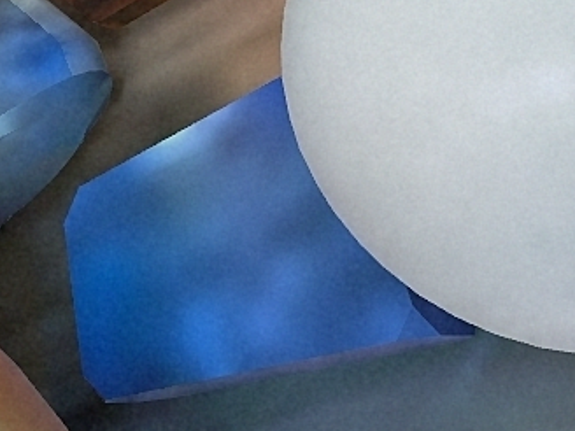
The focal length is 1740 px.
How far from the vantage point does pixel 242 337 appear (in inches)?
7.30

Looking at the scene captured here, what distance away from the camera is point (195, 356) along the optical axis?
7.45 inches

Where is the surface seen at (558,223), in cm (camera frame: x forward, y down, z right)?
(14.0, 0.1, 2.1)

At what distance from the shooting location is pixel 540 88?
136 mm

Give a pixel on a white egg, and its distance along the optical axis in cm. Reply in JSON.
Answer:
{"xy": [486, 84], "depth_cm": 13.7}

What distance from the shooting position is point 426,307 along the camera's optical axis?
0.572ft

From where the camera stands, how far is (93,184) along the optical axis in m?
0.202

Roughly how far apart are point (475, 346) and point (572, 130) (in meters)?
0.050

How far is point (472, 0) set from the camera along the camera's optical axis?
137mm

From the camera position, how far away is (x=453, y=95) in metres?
0.139

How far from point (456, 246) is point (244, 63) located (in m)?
0.067

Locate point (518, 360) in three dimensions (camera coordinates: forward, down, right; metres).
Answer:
(0.179, 0.015, 0.023)

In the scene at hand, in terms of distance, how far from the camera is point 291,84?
0.501 feet
